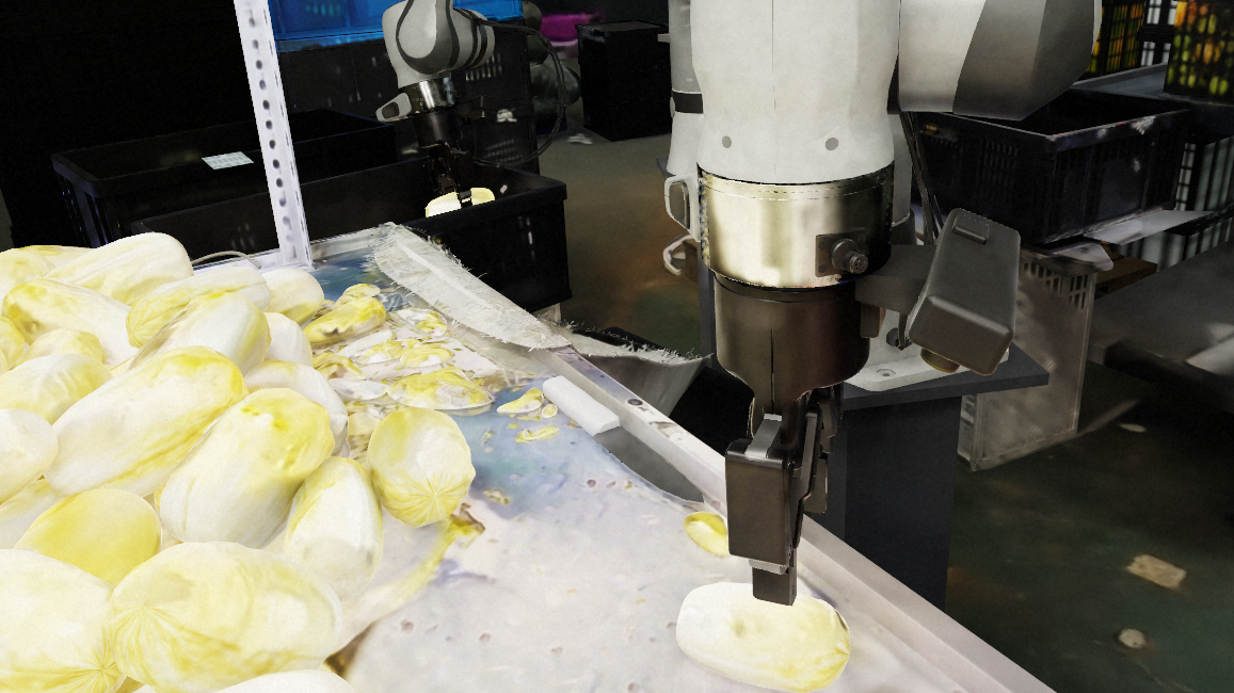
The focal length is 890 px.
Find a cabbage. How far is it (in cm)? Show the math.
Position in the image: (732, 628)
Edges: (678, 618), (849, 654)
Size in pixels = √((849 − 678)² + (654 − 618)²) = 175 px
Physical size ≈ 9.8 cm
Depth = focal length × physical size ÷ size in pixels = 890 × 9.8 ÷ 175 = 49.8 cm
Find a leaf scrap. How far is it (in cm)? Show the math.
Position in the image: (405, 390)
Edges: (388, 388), (481, 388)
Size in pixels = 481 − 388 = 93 px
Physical size ≈ 9.3 cm
Depth = focal length × physical size ÷ size in pixels = 890 × 9.3 ÷ 93 = 89.0 cm
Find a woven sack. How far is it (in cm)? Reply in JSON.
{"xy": [466, 297], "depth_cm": 101.7}
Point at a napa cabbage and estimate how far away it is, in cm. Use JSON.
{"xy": [254, 466], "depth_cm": 60.0}
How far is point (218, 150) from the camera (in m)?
1.874
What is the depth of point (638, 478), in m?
0.710
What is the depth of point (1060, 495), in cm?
199.7
